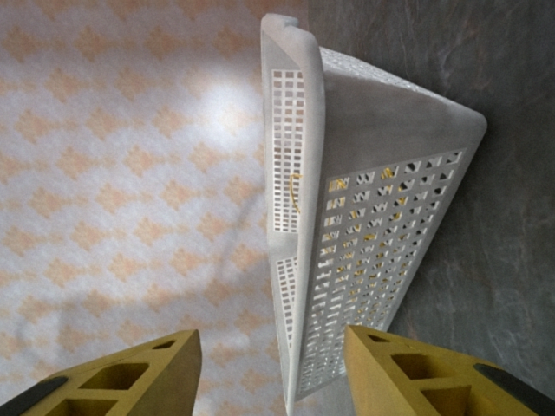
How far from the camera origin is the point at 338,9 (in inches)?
13.39

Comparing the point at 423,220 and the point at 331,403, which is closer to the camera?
the point at 423,220

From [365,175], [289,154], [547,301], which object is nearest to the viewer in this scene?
[547,301]

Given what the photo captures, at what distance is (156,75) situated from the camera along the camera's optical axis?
1.644 ft

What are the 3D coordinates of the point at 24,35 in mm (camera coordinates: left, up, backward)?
(455, 311, -472)

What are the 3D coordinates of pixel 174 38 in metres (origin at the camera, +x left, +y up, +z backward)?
(0.195, 0.321, -0.499)

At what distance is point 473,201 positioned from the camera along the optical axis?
0.15 meters

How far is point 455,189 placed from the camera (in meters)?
0.15

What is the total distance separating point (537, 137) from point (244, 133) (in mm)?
469

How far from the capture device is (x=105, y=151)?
0.51 metres

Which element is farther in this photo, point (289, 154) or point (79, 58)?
point (79, 58)

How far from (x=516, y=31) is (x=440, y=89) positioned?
0.05 m

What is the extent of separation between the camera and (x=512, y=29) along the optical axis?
0.12m

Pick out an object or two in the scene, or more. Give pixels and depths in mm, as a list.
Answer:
- white plastic basket [370,118]: 103 mm

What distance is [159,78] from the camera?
19.79 inches

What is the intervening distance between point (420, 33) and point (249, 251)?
46.0 cm

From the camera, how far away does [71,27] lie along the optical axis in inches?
18.84

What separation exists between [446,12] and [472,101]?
6.3cm
